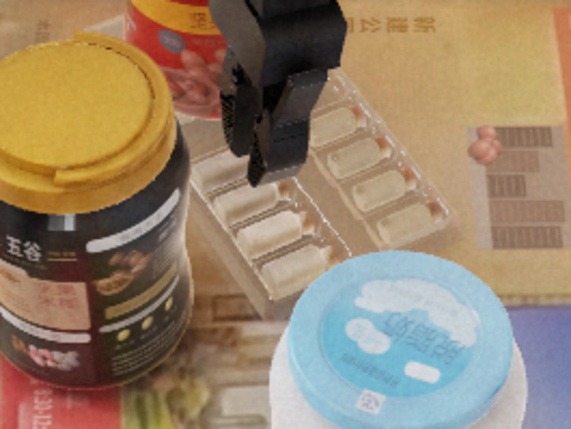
The camera is separated from the translucent vial seen at (378, 186) by 1.45 metres.
Point (85, 9) is more remote from the camera than the black jar seen at (106, 277) by 0.32 metres.
The actual distance between point (24, 315) and the white vial seen at (268, 240) is close to 0.18 metres.
